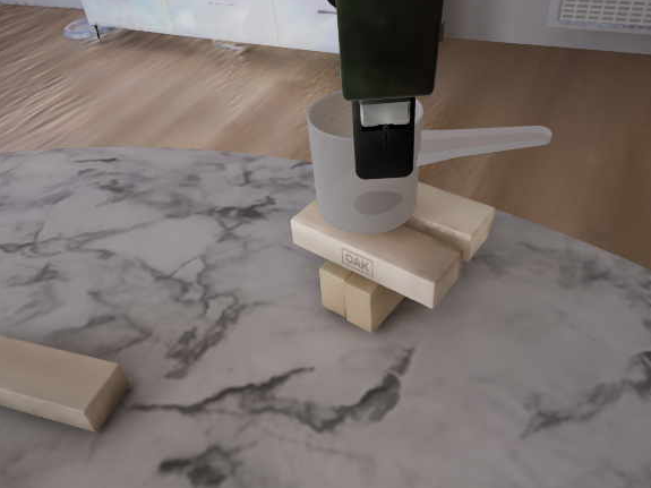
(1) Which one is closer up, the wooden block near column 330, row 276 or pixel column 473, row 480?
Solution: Pixel column 473, row 480.
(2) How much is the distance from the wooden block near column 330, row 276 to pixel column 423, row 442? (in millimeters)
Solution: About 80 mm.
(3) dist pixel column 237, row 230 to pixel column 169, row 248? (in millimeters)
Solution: About 39 mm.
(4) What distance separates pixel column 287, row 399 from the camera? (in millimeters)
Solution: About 235 mm.
